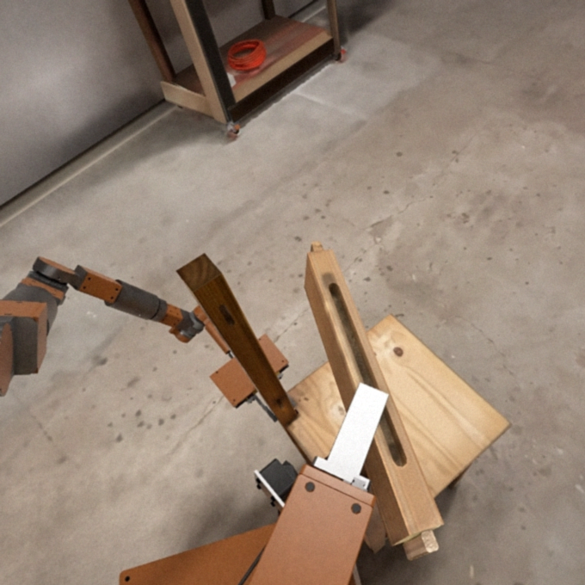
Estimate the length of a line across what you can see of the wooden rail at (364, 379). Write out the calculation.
Physical size ≈ 27.5 cm
Edge pixels: (318, 241), (424, 555)
Size in pixels = √((424 - 318)² + (555 - 241)²) = 331 px
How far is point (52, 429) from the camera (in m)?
1.517
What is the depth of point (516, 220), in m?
1.786
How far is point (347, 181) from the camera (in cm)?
202.4
